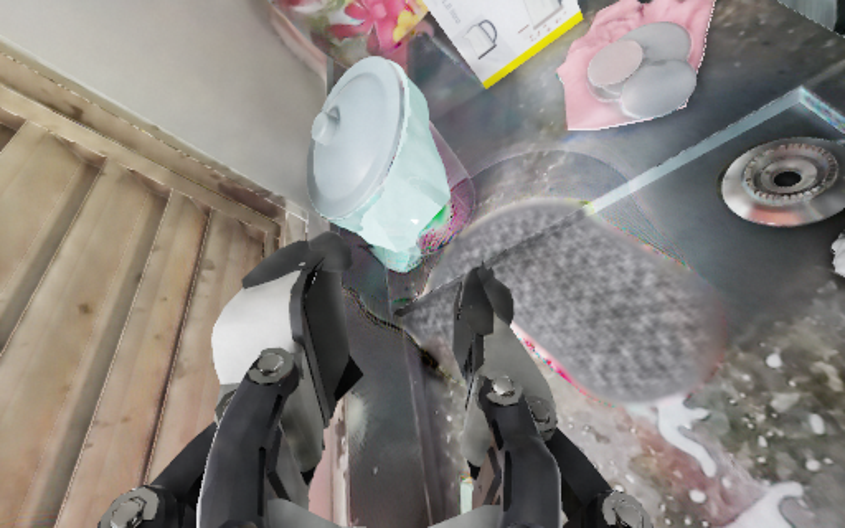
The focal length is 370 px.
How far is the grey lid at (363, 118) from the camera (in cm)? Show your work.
True span ≈ 18.2 cm
Opposite edges: (318, 210), (392, 62)
Apparent span = √((392 - 318)² + (210 - 62)²) = 165 px
Distance from the camera = focal length × true span / apparent span = 370 × 18.2 / 165 = 40.8 cm
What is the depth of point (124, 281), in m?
0.329
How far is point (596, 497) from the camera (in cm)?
7.5
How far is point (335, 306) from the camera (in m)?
0.107
